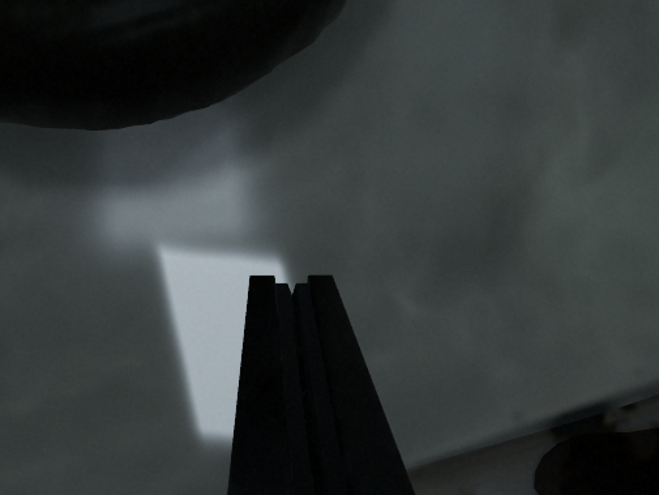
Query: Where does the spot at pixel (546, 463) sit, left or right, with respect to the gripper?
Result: Right
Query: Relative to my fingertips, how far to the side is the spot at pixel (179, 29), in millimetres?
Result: 23 millimetres to the left
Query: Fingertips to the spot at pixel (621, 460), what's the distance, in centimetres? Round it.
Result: Approx. 15 centimetres
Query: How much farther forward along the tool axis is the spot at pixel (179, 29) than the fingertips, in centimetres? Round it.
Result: Approx. 7 centimetres
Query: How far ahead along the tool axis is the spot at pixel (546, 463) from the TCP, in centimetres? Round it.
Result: Approx. 7 centimetres
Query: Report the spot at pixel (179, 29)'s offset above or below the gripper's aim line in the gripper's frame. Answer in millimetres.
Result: 42 millimetres up
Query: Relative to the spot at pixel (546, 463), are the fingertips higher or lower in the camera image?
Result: Higher
